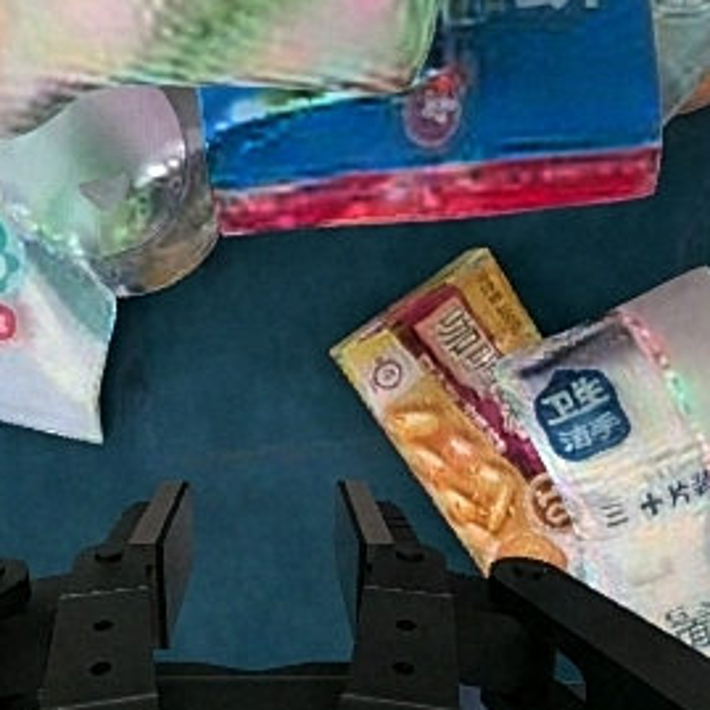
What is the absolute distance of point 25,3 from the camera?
106mm

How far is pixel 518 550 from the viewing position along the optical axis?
11.52 inches

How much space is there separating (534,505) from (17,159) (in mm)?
244

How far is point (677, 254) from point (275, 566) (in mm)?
228

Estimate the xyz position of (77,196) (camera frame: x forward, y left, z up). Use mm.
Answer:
(218, 95, 53)

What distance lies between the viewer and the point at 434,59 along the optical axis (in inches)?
7.54

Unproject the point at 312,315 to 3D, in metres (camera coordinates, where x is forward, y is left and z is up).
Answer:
(0.295, 0.021, 0.017)

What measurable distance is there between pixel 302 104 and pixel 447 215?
52 millimetres

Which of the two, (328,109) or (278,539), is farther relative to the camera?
(278,539)

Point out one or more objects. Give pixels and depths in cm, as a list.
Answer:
- white tissue pack (629, 378): 25.5 cm

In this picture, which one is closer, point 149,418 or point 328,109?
point 328,109

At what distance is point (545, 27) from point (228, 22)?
0.368 feet

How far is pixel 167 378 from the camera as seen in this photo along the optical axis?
0.949ft

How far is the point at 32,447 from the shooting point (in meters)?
0.28

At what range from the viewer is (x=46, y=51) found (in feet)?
0.37

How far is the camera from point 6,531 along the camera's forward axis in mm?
286

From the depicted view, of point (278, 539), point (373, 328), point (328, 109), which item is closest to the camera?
point (328, 109)

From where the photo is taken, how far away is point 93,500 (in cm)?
29.0
